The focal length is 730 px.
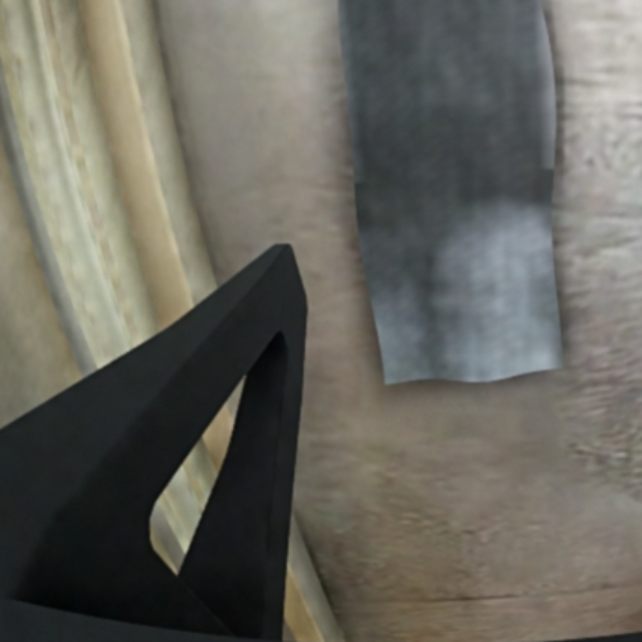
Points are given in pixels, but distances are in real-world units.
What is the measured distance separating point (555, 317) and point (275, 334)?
90 mm

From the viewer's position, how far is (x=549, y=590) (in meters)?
0.247

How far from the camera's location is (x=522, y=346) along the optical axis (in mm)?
183

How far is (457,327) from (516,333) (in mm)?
15

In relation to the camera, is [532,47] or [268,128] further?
[268,128]

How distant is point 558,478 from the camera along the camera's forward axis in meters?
0.215

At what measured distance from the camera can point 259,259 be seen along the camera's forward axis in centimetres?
11.2

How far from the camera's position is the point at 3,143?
0.465ft

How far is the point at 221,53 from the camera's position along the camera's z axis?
0.160 metres

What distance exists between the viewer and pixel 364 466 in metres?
0.224

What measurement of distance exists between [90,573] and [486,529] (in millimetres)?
191

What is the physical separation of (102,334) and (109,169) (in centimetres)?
3.8

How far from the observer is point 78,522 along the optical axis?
0.201 ft

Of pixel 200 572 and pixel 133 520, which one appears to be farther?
pixel 200 572

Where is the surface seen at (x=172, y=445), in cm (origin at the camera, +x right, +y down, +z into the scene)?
(-1.6, 1.4, 7.9)

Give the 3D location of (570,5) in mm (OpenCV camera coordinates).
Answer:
(53, -68, 140)
